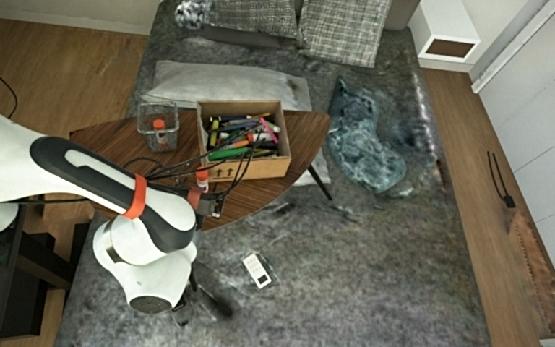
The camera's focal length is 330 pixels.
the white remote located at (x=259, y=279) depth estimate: 1.28 m
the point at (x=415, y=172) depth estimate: 1.69 m
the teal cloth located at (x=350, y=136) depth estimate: 1.62 m
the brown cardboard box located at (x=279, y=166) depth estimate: 0.89 m
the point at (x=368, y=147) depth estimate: 1.60 m
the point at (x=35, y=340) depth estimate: 1.51 m
